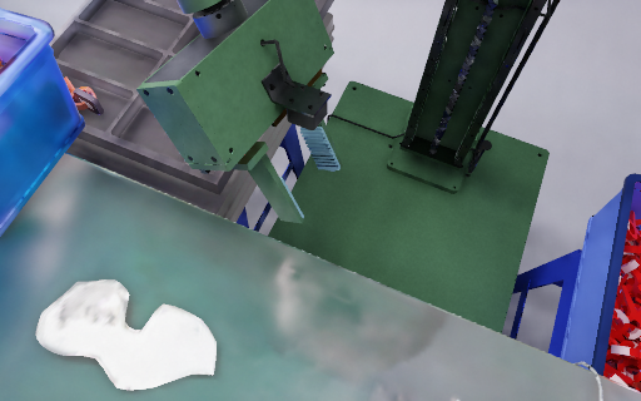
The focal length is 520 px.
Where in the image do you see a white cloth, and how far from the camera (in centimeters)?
(95,312), 51.9 centimeters

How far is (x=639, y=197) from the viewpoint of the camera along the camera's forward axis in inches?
35.75

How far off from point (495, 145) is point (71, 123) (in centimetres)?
93.2

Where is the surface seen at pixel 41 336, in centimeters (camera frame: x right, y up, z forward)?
(-27.1, -13.2, 50.6)

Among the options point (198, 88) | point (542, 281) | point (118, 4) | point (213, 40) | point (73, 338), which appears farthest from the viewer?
point (542, 281)

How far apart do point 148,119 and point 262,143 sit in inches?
21.45

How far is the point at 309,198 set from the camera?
1149 millimetres

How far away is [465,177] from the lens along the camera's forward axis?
118.7cm

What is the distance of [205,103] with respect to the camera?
33.7 cm

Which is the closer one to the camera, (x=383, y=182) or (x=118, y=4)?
(x=118, y=4)

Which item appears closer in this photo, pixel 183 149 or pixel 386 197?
pixel 183 149

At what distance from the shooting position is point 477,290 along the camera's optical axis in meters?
1.064

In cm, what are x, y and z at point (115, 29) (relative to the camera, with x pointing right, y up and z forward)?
(-37.6, 31.4, 95.7)

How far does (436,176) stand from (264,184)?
0.809 metres

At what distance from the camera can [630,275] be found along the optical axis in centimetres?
89.5

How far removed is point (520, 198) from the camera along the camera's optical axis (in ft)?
3.825

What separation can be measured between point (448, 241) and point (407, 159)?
209mm

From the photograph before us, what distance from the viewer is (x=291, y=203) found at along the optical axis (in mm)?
425
